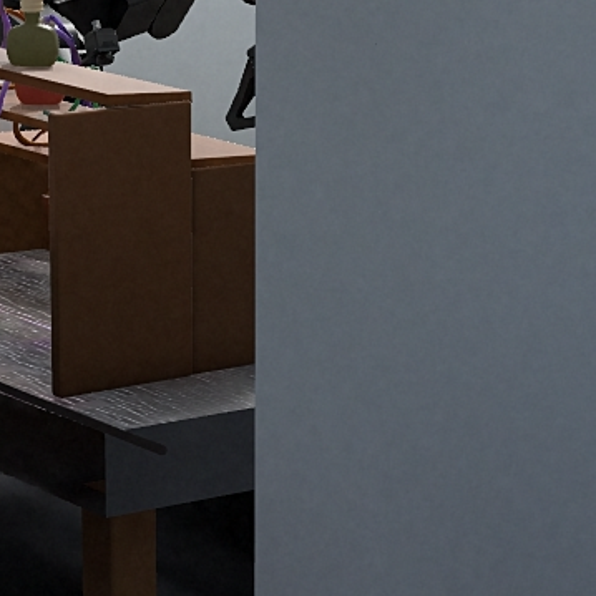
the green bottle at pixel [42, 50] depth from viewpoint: 1.99 meters.
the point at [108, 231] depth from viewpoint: 1.88 meters.
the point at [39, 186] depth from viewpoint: 2.37 meters.
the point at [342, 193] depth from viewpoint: 1.56 meters.
